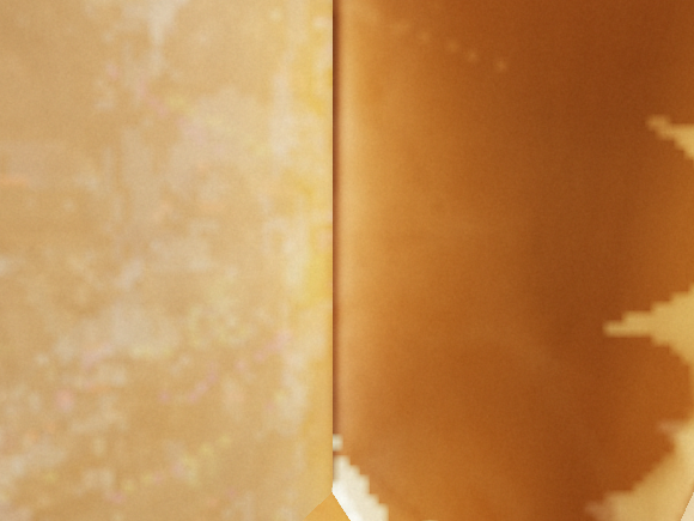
**Question:** Quick one: depth of the point at <522, 134>?
A: 10.5cm
B: 18.3cm
**Answer:** B

**Question:** What depth would a depth sensor at the camera report for the point at <294, 220>?
A: 39.2cm
B: 27.8cm
**Answer:** A

**Question:** What is the distance between the camera and the point at <206, 180>?
A: 31.7cm
B: 147.3cm
C: 68.4cm
**Answer:** A

**Question:** What is the Euclidean distance between the point at <206, 180> and the point at <584, 52>?
A: 35.7cm
B: 17.0cm
C: 75.1cm
**Answer:** A

**Question:** How far back from the lens is the point at <1, 143>?
A: 17.0cm
B: 47.1cm
C: 33.5cm
D: 23.9cm
**Answer:** D

**Question:** Depth comparison between the point at <584, 52> and the point at <506, 358>: which is farther?
A: the point at <506, 358>
B: the point at <584, 52>
**Answer:** A

**Question:** Check: the point at <619, 210> nearer than 9cm to camera?
A: Yes
B: No
**Answer:** B

